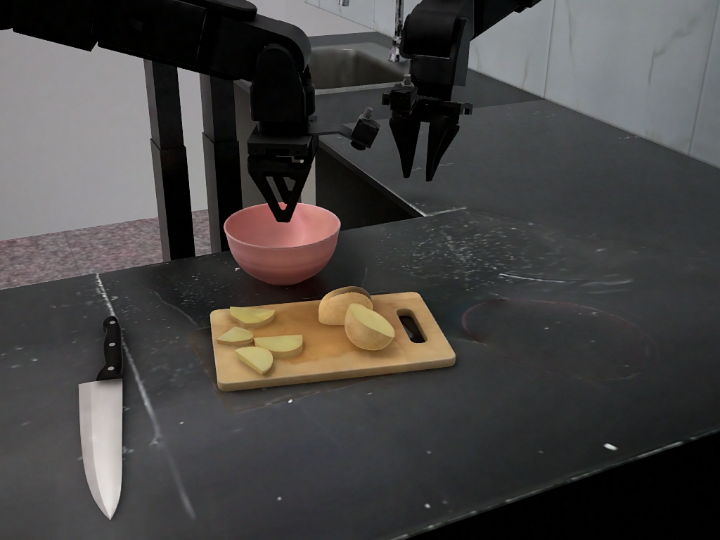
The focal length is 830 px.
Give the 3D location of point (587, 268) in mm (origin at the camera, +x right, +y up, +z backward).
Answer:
(310, 1, -1135)

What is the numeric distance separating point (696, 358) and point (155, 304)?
641mm

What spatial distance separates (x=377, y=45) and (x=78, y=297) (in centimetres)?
162.1

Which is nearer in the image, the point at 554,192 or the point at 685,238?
the point at 685,238

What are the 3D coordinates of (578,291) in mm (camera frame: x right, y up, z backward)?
(282, -28, -1076)

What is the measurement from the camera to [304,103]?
34.56 inches

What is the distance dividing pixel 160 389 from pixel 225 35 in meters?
0.371

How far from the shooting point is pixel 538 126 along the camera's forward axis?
173.9 cm

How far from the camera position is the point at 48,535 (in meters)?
0.680

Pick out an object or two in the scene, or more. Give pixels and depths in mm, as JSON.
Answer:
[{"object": "large potato slice", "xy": [258, 318], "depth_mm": 970}, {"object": "steel kitchen knife", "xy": [109, 391], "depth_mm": 849}, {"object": "thick potato end slice", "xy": [252, 358], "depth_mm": 883}, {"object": "pink bowl", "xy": [287, 266], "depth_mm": 1025}, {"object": "half-moon potato slice", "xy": [293, 348], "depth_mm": 908}]

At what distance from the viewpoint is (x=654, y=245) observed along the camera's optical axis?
120.9cm

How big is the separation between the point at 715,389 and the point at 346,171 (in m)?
1.133

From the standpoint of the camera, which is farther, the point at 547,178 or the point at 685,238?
the point at 547,178

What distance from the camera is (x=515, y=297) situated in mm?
1058

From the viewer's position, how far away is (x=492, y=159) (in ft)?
5.067

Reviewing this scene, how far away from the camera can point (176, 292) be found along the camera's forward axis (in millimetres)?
1060

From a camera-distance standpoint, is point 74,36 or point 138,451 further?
point 74,36

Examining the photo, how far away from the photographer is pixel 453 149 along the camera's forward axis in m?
1.594
